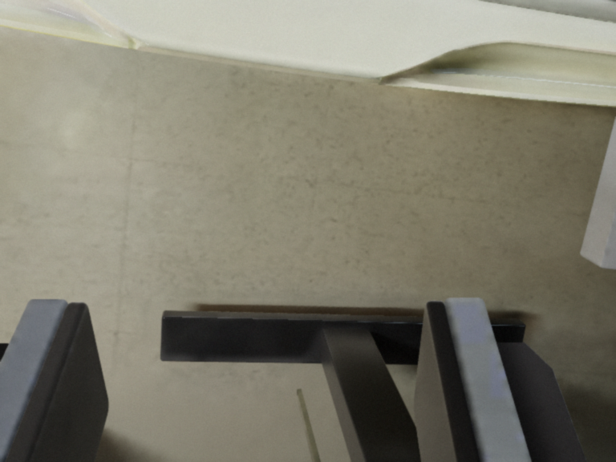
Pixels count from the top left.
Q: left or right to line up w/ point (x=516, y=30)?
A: Right.
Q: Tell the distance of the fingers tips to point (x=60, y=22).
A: 0.251 metres.
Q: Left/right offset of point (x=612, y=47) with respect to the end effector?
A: 0.140 metres to the right.
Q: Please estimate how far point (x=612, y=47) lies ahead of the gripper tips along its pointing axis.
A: 0.225 metres.
